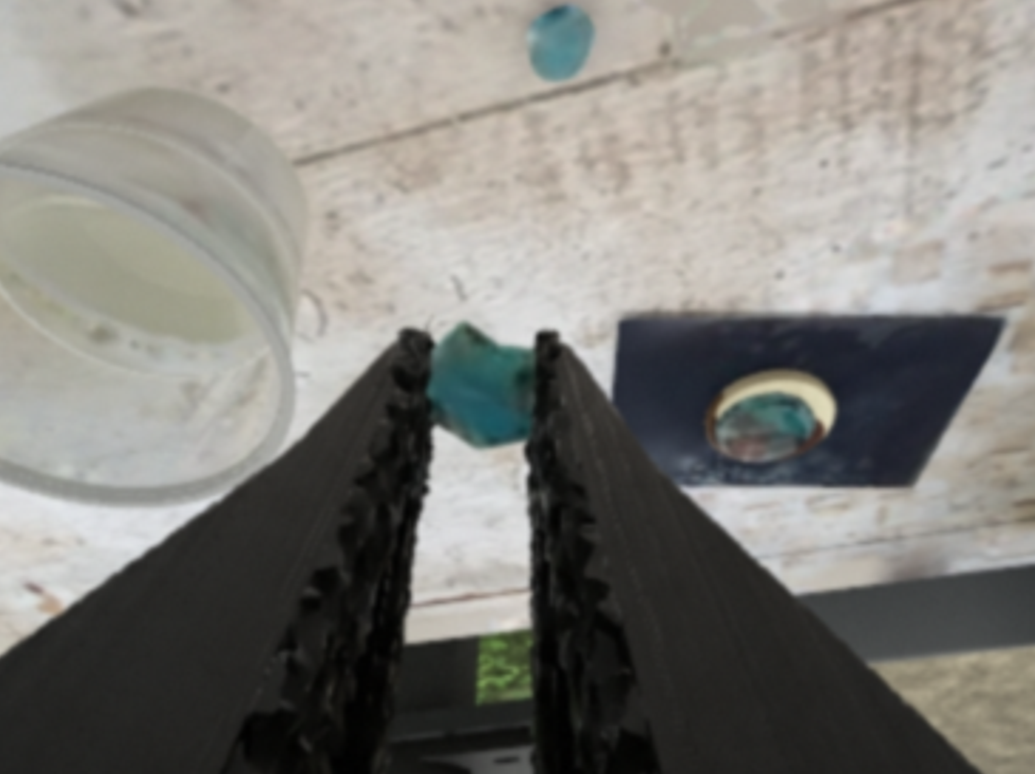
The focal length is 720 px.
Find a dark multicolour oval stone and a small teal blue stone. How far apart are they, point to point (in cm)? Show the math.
Dark multicolour oval stone: pixel (752, 440), depth ≈ 22.9 cm
Small teal blue stone: pixel (565, 38), depth ≈ 16.1 cm
Difference in the image plane ≈ 12.1 cm
Depth difference = 22.9 - 16.1 = 6.8 cm
Distance = √(difference in the image plane² + depth difference²) = √(12.1² + 6.8²) = 13.9 cm
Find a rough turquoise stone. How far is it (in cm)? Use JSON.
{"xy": [489, 378], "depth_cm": 9.5}
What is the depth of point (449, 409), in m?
0.099
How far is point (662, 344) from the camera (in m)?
0.218
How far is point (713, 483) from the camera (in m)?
0.259
